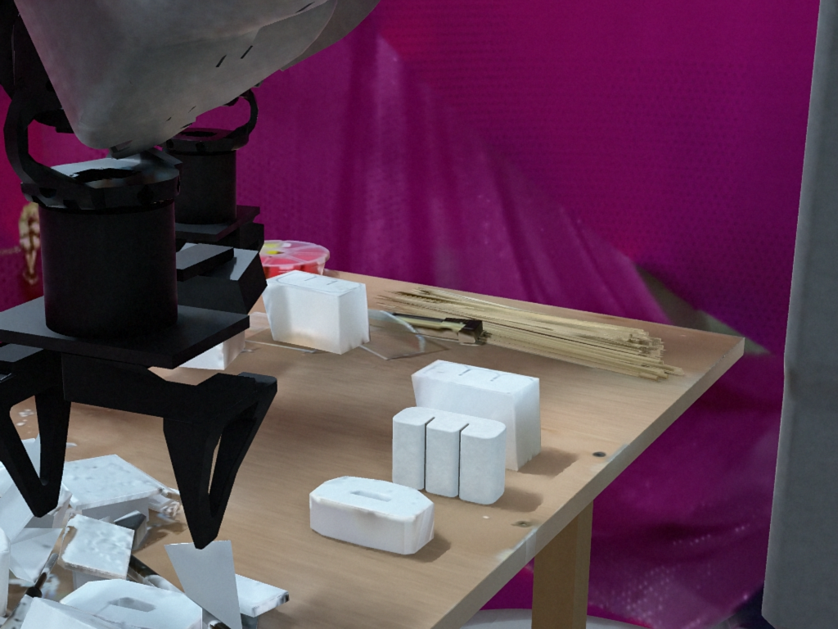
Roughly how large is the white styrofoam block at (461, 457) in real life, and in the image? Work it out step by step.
True span ≈ 7.1 cm
Edges: (392, 444), (504, 465)
Apparent span = √((504 - 392)² + (465 - 444)²) = 114 px
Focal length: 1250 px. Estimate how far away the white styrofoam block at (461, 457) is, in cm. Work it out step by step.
Distance from the camera = focal length × true span / apparent span = 1250 × 7.1 / 114 = 77.9 cm
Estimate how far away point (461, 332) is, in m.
1.06
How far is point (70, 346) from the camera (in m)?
0.53
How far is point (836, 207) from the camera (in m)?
0.49
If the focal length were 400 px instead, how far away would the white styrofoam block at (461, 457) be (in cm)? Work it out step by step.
Distance from the camera = focal length × true span / apparent span = 400 × 7.1 / 114 = 24.9 cm
